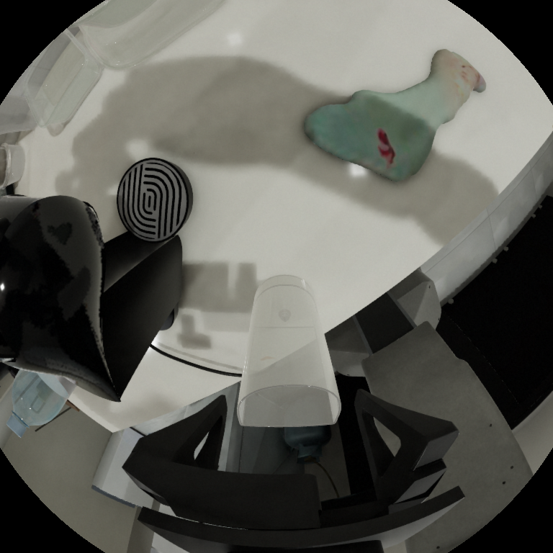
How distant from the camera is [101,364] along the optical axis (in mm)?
122

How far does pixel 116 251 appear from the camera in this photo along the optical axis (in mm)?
213

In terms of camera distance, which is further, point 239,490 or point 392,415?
point 392,415

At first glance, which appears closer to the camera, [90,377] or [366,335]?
[90,377]

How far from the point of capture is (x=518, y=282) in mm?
731

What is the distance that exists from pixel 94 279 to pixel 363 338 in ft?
1.67

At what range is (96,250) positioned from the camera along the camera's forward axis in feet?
0.34

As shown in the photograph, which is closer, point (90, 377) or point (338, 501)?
point (90, 377)

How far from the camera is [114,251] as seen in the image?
8.28 inches

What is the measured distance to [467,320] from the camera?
90.7cm

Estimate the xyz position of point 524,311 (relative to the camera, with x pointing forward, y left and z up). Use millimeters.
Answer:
(625, -1270, -179)

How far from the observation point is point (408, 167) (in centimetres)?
21.3

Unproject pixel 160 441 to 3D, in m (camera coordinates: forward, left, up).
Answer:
(0.064, 0.047, -0.066)

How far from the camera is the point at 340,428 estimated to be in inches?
39.93

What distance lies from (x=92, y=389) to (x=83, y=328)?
0.267ft

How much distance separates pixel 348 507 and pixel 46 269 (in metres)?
0.18

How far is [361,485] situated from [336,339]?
0.78m
